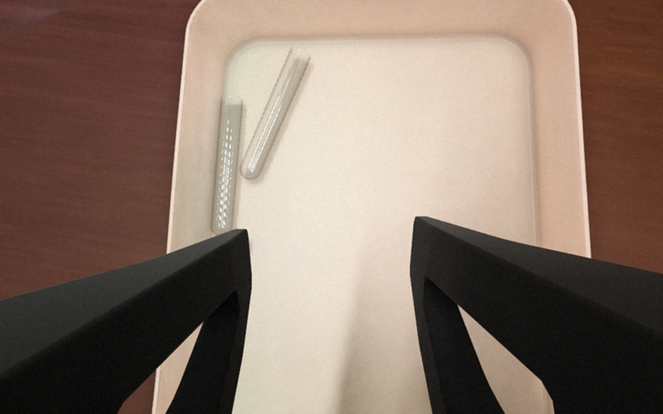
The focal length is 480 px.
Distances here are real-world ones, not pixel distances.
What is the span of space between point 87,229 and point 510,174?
226 millimetres

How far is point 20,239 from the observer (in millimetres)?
263

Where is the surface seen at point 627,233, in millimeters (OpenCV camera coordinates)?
(146, 13, 236)

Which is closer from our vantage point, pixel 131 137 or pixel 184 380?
pixel 184 380

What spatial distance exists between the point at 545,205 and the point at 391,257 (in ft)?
0.254

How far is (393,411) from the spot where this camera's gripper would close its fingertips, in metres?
0.154

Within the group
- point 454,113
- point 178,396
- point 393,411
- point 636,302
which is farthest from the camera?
point 454,113

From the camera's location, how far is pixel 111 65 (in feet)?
0.910

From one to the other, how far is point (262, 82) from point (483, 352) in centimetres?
18.0

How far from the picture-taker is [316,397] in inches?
9.07

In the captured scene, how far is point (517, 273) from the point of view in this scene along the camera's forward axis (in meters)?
0.049

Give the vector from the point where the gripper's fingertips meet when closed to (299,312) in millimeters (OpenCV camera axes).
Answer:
(-16, 43, 135)

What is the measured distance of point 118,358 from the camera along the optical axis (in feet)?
0.146

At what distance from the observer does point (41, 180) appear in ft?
0.881

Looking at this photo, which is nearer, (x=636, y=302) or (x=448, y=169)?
(x=636, y=302)

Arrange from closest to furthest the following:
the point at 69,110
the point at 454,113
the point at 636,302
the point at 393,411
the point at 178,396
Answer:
1. the point at 636,302
2. the point at 178,396
3. the point at 393,411
4. the point at 454,113
5. the point at 69,110

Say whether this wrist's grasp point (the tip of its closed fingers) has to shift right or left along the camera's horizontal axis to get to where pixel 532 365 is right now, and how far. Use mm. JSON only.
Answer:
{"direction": "right", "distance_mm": 20}

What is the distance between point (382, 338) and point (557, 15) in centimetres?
17.2

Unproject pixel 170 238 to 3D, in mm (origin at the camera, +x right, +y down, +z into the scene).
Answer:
(-70, 14, 209)

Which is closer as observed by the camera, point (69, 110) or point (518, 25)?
point (518, 25)

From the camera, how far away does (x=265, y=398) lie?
0.233m

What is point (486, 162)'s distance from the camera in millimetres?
243

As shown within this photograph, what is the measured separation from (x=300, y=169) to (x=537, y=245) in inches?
4.91

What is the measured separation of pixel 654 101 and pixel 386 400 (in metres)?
0.203

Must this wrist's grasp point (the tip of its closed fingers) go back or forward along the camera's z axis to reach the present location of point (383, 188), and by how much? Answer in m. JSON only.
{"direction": "forward", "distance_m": 0.143}

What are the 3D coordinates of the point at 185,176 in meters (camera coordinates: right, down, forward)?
(-0.068, -0.014, 0.222)

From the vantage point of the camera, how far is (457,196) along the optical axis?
242 millimetres
